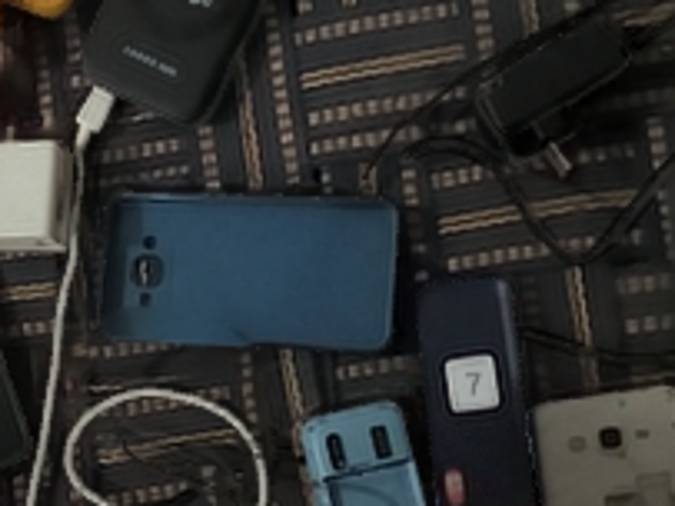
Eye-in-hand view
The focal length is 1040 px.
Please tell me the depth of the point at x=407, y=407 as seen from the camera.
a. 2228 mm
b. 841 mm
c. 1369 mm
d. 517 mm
d
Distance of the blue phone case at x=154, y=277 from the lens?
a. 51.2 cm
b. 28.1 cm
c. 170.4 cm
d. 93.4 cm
a
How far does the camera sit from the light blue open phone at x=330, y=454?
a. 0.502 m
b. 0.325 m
a
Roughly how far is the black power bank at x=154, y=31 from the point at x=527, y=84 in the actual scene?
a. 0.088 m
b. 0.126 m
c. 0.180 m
c
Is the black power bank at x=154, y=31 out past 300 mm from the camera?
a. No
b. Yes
b
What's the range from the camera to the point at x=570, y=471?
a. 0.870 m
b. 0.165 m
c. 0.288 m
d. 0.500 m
d
